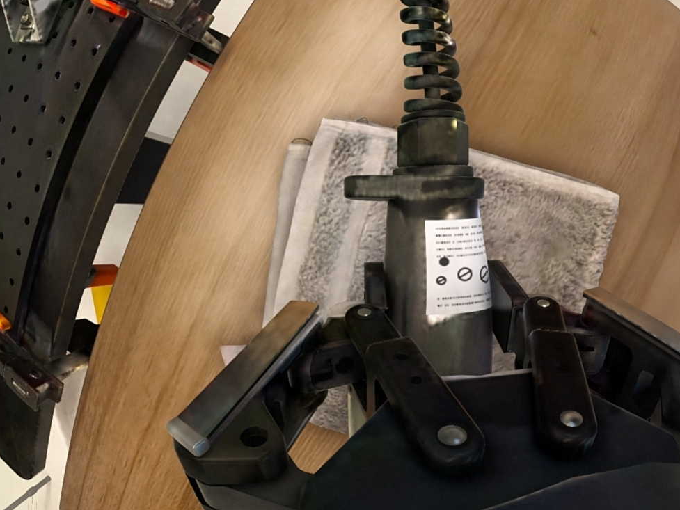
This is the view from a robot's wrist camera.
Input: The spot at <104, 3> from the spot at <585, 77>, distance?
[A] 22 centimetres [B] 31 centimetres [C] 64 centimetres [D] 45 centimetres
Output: B
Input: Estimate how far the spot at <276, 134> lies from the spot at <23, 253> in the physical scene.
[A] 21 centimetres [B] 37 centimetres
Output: A
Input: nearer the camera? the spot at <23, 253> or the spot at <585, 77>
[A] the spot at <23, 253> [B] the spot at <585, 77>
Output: B
